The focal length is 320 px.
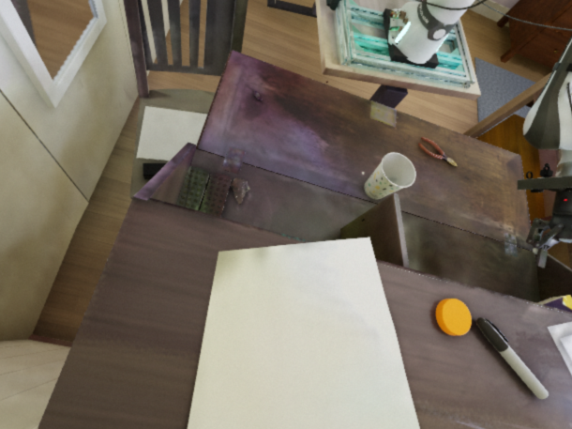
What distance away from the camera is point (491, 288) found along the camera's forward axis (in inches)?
33.27

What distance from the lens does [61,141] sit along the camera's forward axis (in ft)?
3.459

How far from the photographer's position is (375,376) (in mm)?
436

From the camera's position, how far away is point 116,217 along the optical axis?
4.658ft

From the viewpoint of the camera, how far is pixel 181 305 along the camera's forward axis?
402mm

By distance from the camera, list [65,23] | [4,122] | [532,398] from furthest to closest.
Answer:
[65,23], [4,122], [532,398]

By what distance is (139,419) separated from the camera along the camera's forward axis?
355mm

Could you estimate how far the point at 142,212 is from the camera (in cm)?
42.4

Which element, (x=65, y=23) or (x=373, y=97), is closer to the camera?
(x=65, y=23)

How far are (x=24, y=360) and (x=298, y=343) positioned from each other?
0.786 meters

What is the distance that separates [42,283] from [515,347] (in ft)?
4.680

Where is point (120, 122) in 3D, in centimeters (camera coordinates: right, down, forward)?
(-76.9, -42.8, 150.0)

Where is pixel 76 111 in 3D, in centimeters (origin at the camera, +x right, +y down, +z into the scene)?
(-71.0, -35.0, 109.2)

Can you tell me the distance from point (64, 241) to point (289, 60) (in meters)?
1.547

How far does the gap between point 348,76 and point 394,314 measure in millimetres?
846

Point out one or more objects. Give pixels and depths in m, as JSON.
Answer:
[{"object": "grey marker", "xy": [522, 374], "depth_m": 0.483}, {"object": "chair", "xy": [220, 12], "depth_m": 0.963}, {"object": "dimpled rectangular block", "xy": [214, 199], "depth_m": 0.699}, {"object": "patterned paper cup", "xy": [384, 179], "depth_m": 0.740}]

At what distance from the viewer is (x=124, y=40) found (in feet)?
4.251

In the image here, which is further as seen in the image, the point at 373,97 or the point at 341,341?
the point at 373,97
